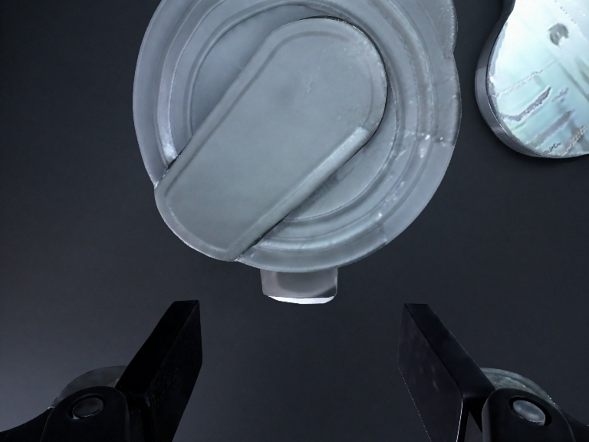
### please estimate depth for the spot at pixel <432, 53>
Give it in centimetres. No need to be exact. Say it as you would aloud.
nine centimetres

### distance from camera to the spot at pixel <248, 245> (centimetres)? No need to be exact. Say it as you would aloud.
ten centimetres

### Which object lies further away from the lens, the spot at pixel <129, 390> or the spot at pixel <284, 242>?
the spot at pixel <284, 242>

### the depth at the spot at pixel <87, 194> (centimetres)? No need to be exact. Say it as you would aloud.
thirty-three centimetres

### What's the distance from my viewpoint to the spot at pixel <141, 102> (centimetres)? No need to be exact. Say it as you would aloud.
nine centimetres

